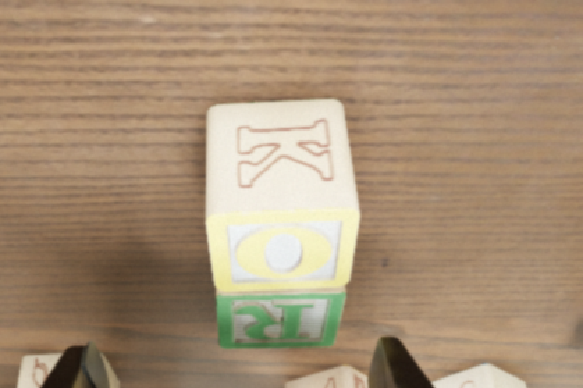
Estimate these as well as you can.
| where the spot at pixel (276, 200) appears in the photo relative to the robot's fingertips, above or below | Above. |
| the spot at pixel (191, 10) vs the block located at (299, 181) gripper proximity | The block located at (299, 181). |
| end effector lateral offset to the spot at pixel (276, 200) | Right: 0.3 inches. |
